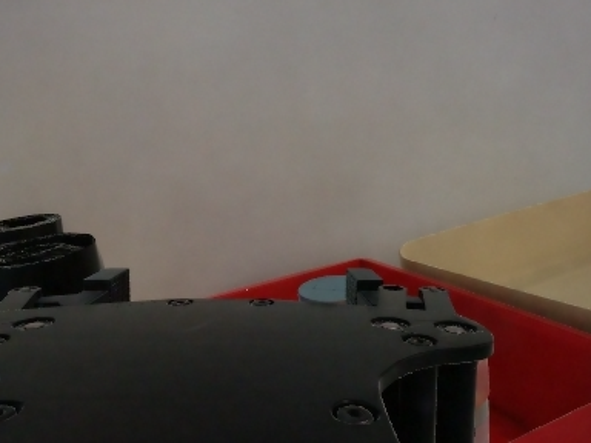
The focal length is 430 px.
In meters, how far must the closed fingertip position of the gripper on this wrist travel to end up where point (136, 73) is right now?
0.27

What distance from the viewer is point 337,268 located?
38.7 centimetres

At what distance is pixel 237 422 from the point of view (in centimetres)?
4.2

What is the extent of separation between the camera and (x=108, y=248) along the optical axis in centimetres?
34.6

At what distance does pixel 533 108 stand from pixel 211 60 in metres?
0.38

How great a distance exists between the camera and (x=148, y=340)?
0.06 meters

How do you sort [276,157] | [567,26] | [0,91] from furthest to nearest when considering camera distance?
1. [567,26]
2. [276,157]
3. [0,91]

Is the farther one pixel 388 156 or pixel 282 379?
pixel 388 156

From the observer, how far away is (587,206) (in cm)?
51.8

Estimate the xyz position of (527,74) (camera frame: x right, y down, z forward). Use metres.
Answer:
(0.262, -0.167, 0.508)

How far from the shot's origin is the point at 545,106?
52.7 centimetres

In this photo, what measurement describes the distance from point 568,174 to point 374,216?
0.29 meters

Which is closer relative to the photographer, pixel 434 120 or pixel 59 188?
pixel 59 188

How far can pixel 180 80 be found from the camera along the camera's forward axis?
351 mm

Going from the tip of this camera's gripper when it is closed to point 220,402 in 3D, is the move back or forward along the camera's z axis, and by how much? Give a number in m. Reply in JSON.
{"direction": "back", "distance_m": 0.092}

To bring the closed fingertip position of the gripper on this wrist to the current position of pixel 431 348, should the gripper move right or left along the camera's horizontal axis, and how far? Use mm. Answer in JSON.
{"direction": "right", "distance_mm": 38}

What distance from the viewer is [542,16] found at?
0.51 metres

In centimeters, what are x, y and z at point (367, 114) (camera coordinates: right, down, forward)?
(7.0, -10.5, 42.9)

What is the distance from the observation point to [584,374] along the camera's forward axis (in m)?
0.23

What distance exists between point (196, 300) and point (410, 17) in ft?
1.41

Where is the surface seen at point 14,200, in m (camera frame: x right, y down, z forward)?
(-0.212, -0.016, 0.313)

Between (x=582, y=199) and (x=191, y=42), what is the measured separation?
1.511ft

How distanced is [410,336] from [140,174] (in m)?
0.32

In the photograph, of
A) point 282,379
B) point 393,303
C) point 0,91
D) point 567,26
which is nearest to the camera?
point 282,379

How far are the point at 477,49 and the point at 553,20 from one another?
0.12 meters

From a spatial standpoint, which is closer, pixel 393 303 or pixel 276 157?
pixel 393 303

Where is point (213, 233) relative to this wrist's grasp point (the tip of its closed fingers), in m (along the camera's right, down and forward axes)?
(-0.055, -0.014, 0.243)
